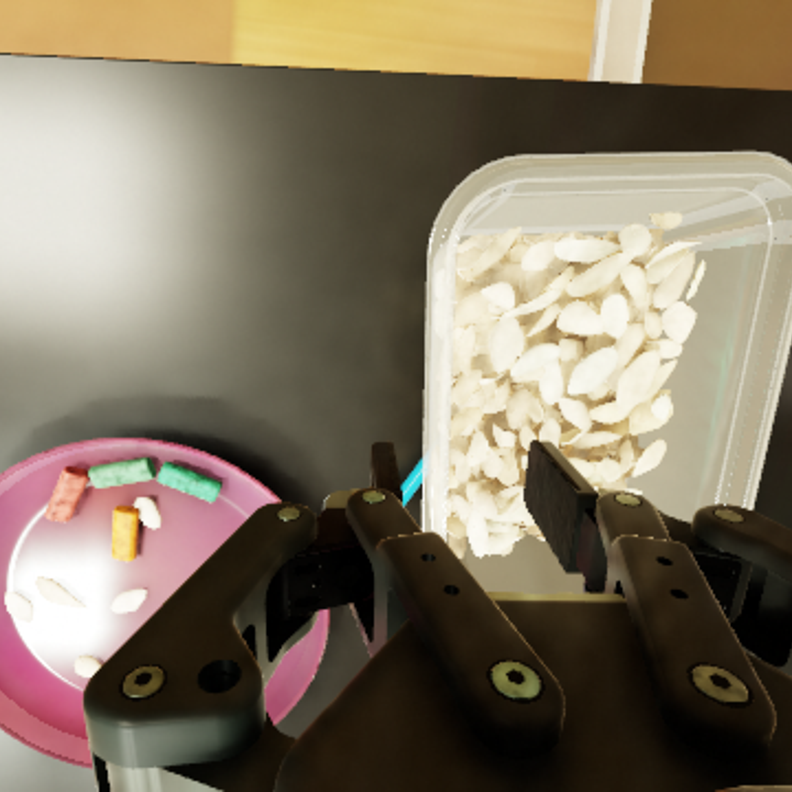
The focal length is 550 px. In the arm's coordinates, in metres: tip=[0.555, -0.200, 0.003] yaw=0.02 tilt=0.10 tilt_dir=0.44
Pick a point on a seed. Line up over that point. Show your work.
Seed: at (599, 361)
Spot straight below the gripper: (436, 439)
Error right in the image ≈ 0.075 m
Error up in the image ≈ 0.019 m
Image right, in the arm's axes = (cos(yaw), sin(yaw)) = (cos(0.02), sin(0.02)) = (1.000, 0.020)
Image up, in the arm's axes = (-sin(yaw), cos(yaw)) = (-0.020, 1.000)
Move = error right × image right + error up × image up = 0.075 × (1.000, 0.020) + 0.019 × (-0.020, 1.000) = (0.075, 0.021) m
Goal = tip + move = (0.555, -0.200) + (0.075, 0.021) = (0.630, -0.179) m
Distance to move = √(0.075² + 0.021²) = 0.078 m
Lined up before the move (within 0.02 m)? 0.078 ≥ 0.02, so no
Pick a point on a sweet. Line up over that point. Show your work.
Sweet: at (122, 518)
Spot straight below the gripper: (436, 439)
Error right in the image ≈ -0.133 m
Error up in the image ≈ -0.060 m
Image right, in the arm's axes = (cos(yaw), sin(yaw)) = (cos(0.02), sin(0.02)) = (1.000, 0.020)
Image up, in the arm's axes = (-sin(yaw), cos(yaw)) = (-0.020, 1.000)
Move = error right × image right + error up × image up = -0.133 × (1.000, 0.020) + (-0.060) × (-0.020, 1.000) = (-0.132, -0.063) m
Goal = tip + move = (0.555, -0.200) + (-0.132, -0.063) = (0.423, -0.263) m
Distance to move = √((-0.132)² + (-0.063)²) = 0.146 m
Lined up before the move (within 0.02 m)? 0.146 ≥ 0.02, so no
